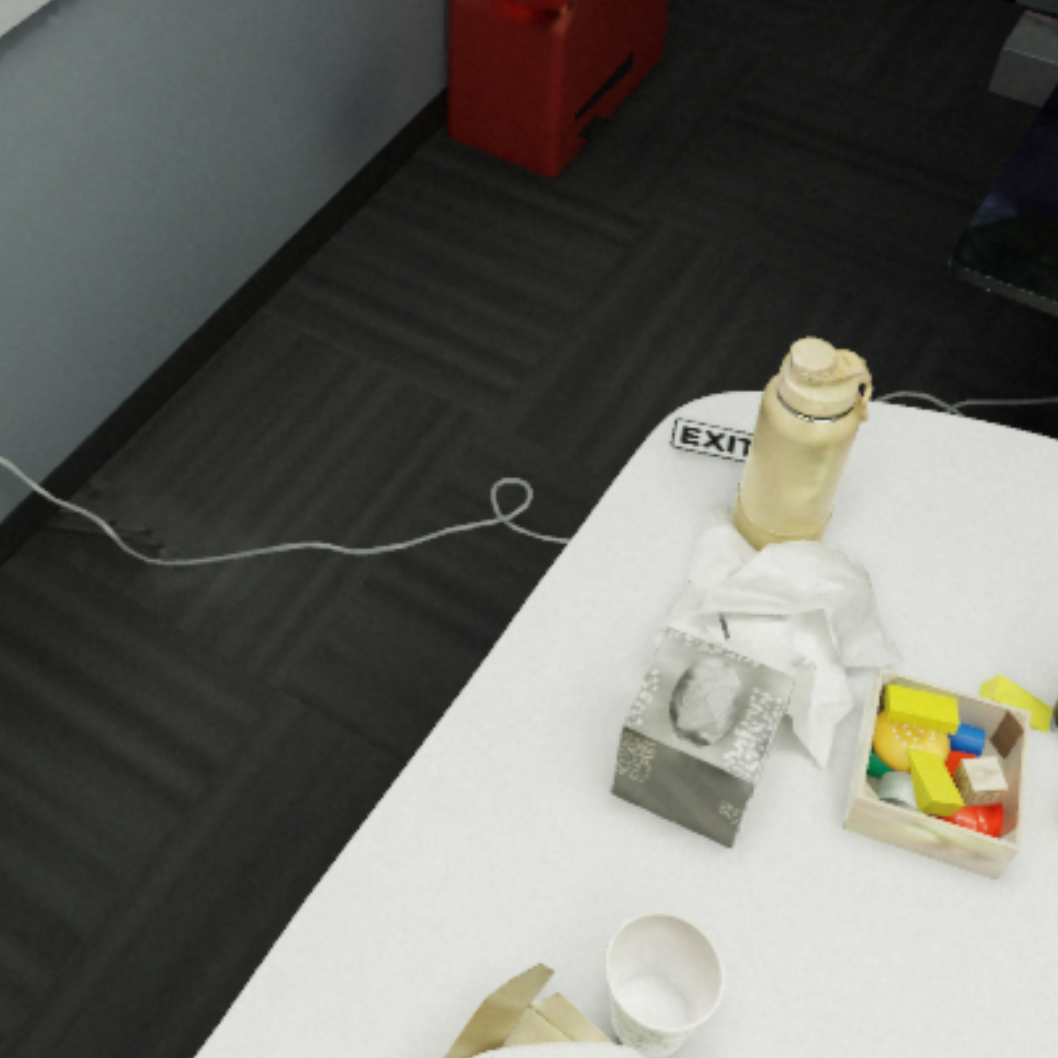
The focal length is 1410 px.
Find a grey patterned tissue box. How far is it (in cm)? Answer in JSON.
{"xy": [683, 754], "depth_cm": 113.7}
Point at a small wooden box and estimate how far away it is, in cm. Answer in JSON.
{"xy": [959, 851], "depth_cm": 117.6}
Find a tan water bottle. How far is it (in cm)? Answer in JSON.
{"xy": [788, 455], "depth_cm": 128.5}
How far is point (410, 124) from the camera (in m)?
2.84
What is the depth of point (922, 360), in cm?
248.7
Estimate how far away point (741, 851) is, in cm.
121.2
